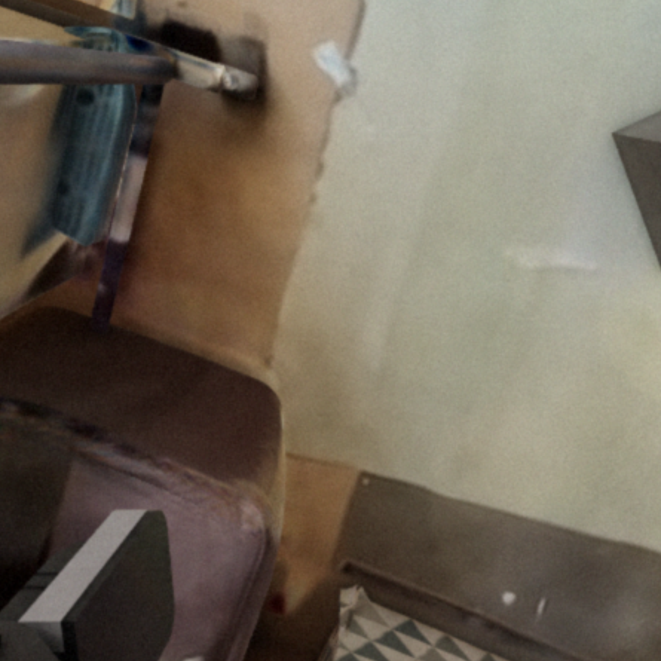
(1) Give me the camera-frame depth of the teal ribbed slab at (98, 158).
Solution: 77.3cm
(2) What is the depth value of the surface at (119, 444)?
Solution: 61.2cm
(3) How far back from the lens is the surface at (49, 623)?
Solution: 11.2cm
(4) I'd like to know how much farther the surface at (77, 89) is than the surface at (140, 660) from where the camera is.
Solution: 62.0cm
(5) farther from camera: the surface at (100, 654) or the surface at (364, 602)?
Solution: the surface at (364, 602)
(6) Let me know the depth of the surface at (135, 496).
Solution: 59.7cm
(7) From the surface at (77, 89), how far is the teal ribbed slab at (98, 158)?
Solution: 5.1cm
